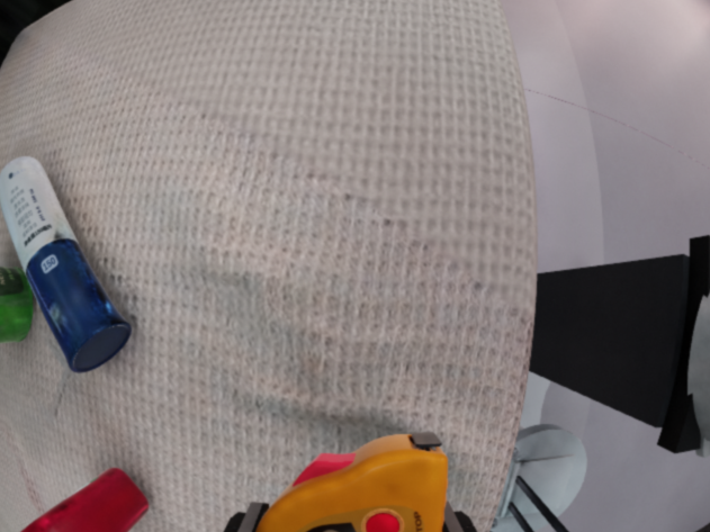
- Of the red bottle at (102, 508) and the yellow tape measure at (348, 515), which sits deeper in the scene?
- The red bottle
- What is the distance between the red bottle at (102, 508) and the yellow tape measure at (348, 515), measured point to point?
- 6.7 inches
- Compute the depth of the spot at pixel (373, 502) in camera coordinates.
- 3.3 inches
